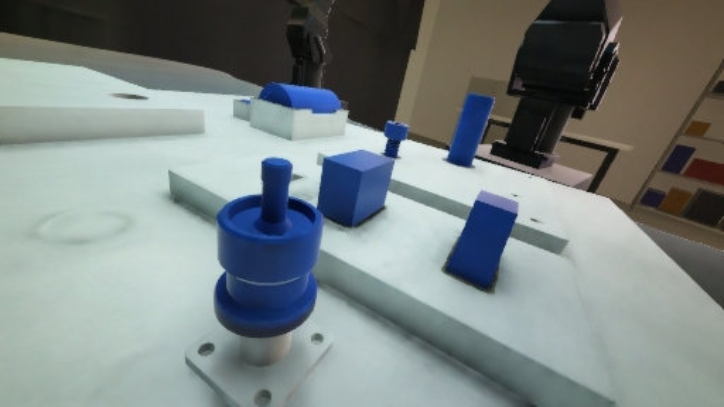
depth from camera for the small blue fastener at column 395, row 134
In mm, please. Tell me briefly.
Depth: 150 mm.
How much distance separates the camera from the small blue angular peg at column 484, row 216 (mm)? Tell me briefly.
61 mm, roughly.
The thick blue cylinder at column 306, row 95 vs the blue upright peg at column 474, row 126: how much deeper into the scene is the first (mm)? Tell me briefly.
29 mm more distance.
Hey, which is nearer the camera, pixel column 263, row 368 or pixel column 601, row 72? Tell me briefly.
Pixel column 263, row 368 is closer.
